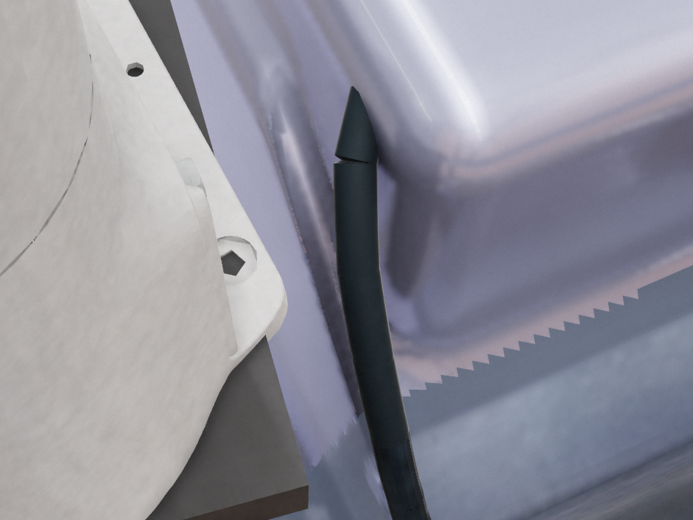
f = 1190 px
Q: The surface at (400, 312) is how far from the surface at (99, 173)?
A: 27.8 centimeters
Q: The surface at (551, 239) is how far from the surface at (155, 139)?
A: 22.6 centimeters
Q: The surface at (27, 469) is how far from the surface at (244, 146)?
A: 29.3 centimeters
Q: Compute the depth of the surface at (99, 173) in camera coordinates.
A: 23.9 centimeters
Q: Which of the surface at (244, 146) and the surface at (551, 239) is at the greater distance from the camera?
A: the surface at (244, 146)
Q: Depth comparison between the surface at (27, 469) and the surface at (400, 312): which is farther?
A: the surface at (400, 312)
Q: Tell me the distance from the viewpoint to the surface at (155, 139).
A: 28.9 centimeters
